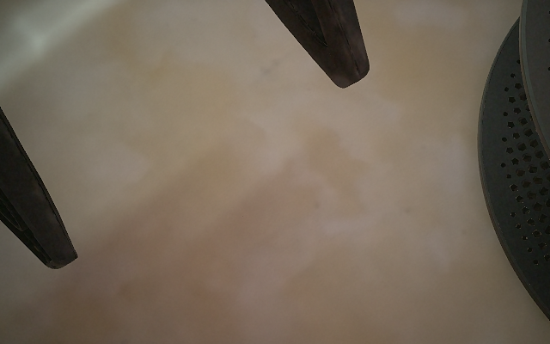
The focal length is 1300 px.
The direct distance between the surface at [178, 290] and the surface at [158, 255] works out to 1.4 centimetres.
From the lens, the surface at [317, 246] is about 43.5 centimetres away.
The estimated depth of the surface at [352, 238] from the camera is 43.8 centimetres.
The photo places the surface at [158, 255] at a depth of 43.0 centimetres.
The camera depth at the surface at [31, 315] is 41.8 centimetres.
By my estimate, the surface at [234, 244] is 43.4 centimetres from the camera.
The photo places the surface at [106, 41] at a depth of 46.8 centimetres.
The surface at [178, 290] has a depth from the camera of 42.5 centimetres.
